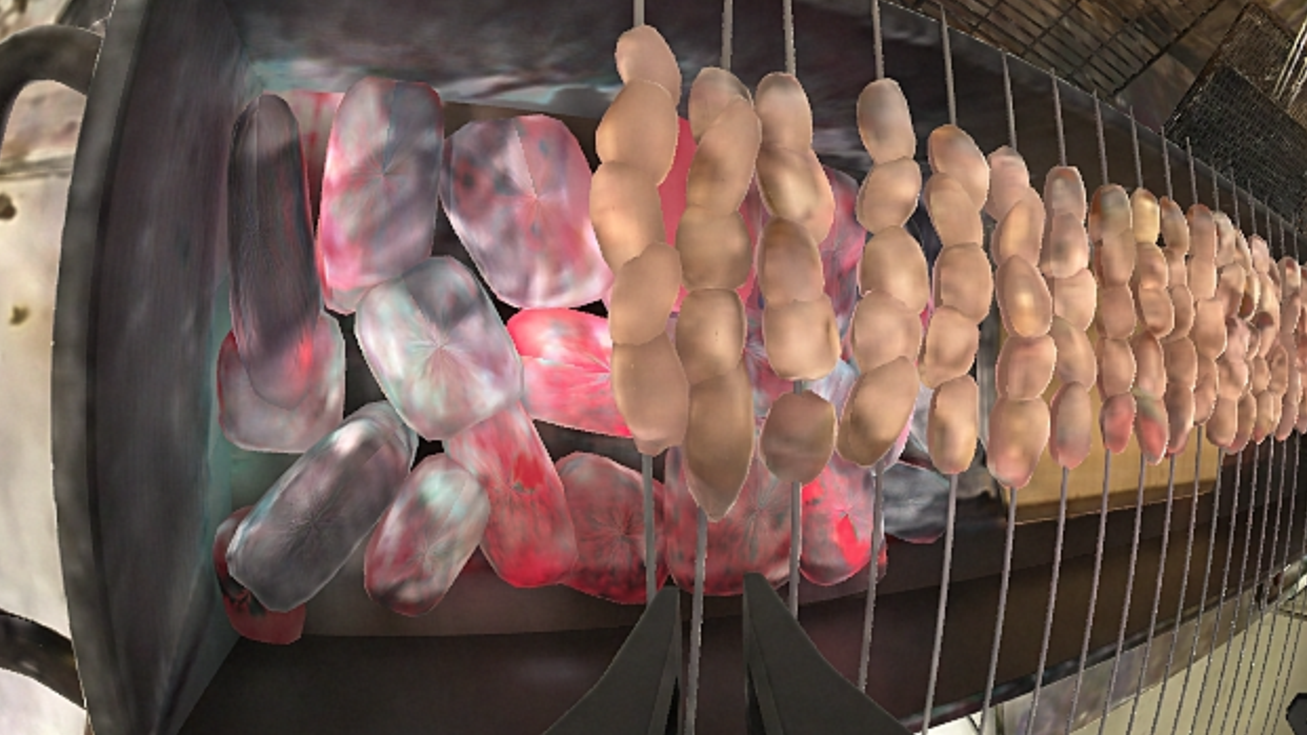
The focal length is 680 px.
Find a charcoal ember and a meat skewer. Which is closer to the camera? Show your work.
Charcoal ember: at (381, 184), depth ≈ 16.2 cm
Meat skewer: at (651, 418), depth ≈ 11.8 cm
Comparison: 11.8 < 16.2
Answer: meat skewer
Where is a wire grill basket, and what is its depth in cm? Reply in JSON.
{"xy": [1232, 127], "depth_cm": 48.3}
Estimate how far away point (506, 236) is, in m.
0.181
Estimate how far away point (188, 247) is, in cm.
13.5
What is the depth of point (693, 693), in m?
0.127
